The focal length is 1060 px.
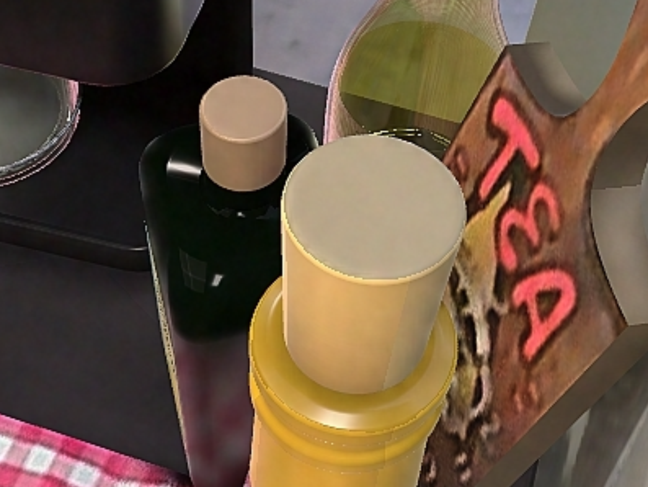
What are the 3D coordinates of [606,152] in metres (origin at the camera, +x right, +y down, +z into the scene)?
(0.089, -0.029, 0.334)

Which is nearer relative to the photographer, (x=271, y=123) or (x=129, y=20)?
(x=271, y=123)

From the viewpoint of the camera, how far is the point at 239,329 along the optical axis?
1.162ft

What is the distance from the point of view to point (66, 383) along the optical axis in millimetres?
512

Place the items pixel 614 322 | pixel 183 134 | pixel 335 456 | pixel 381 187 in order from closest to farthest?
pixel 381 187 → pixel 335 456 → pixel 614 322 → pixel 183 134

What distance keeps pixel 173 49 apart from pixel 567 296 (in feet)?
0.604

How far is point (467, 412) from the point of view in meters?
0.416

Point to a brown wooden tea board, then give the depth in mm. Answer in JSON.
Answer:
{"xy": [547, 298], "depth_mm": 362}

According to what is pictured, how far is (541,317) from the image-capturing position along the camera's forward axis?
36.6 centimetres

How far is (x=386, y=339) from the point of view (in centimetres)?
14.3

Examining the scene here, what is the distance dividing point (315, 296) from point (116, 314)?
1.340 feet

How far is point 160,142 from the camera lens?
37.8cm

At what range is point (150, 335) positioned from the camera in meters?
0.526

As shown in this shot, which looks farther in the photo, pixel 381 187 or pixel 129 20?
pixel 129 20

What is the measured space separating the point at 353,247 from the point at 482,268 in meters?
0.281

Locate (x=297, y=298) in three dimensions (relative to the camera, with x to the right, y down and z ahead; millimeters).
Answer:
(-4, 7, 143)

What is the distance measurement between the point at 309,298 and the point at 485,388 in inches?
10.82

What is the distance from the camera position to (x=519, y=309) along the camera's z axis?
0.380m
